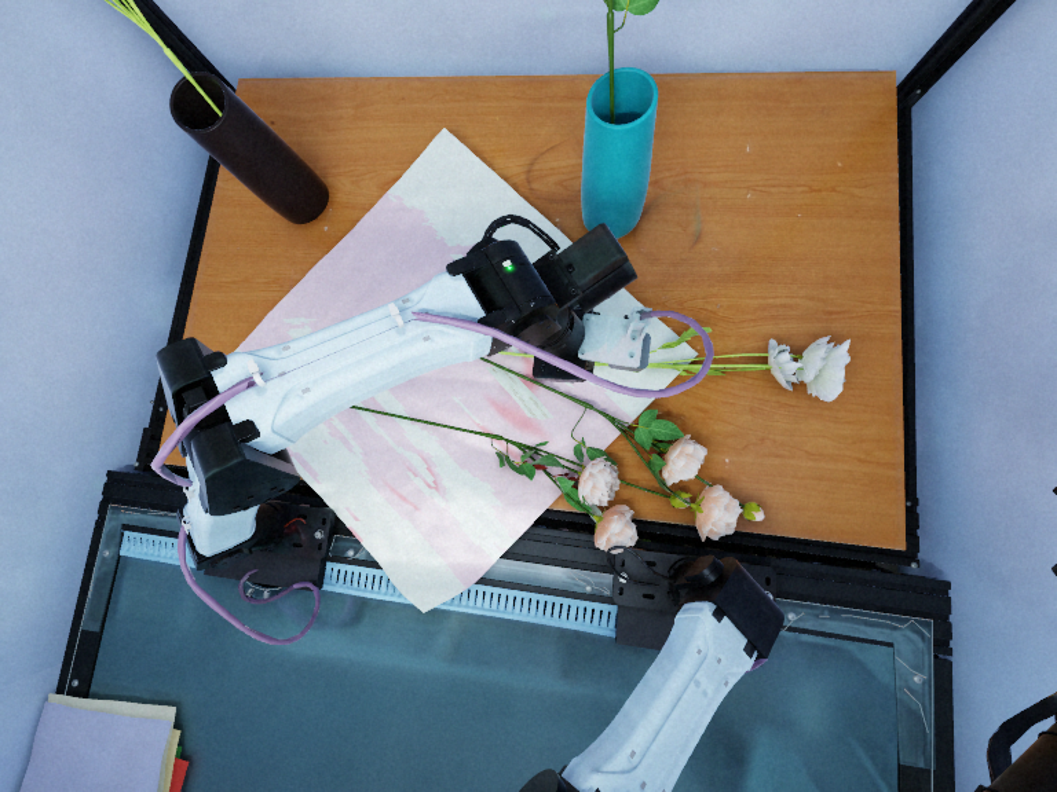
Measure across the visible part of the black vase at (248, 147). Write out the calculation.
Actual span ≈ 8.3 cm
Edge pixels: (228, 170), (269, 126)
Span in pixels = √((269 − 228)² + (170 − 126)²) = 60 px
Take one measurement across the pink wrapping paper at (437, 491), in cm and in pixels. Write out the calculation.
Actual span ≈ 29.2 cm
Edge pixels: (370, 412), (496, 560)
Span in pixels = √((496 − 370)² + (560 − 412)²) = 194 px
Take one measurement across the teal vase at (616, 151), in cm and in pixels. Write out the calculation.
Actual span ≈ 8.2 cm
Edge pixels: (583, 149), (652, 155)
Span in pixels = √((652 − 583)² + (155 − 149)²) = 69 px
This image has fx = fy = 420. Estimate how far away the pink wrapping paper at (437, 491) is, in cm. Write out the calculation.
Depth = focal length × actual span ÷ span in pixels = 420 × 29.2 ÷ 194 = 63.2 cm
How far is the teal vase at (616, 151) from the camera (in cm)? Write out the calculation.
Depth = focal length × actual span ÷ span in pixels = 420 × 8.2 ÷ 69 = 49.9 cm
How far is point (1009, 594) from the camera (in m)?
0.473
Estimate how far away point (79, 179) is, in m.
0.618
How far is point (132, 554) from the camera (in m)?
0.664
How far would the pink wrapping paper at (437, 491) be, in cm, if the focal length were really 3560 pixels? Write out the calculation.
Depth = focal length × actual span ÷ span in pixels = 3560 × 29.2 ÷ 194 = 535.8 cm
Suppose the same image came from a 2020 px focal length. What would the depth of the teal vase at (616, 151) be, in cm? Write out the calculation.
Depth = focal length × actual span ÷ span in pixels = 2020 × 8.2 ÷ 69 = 240.1 cm
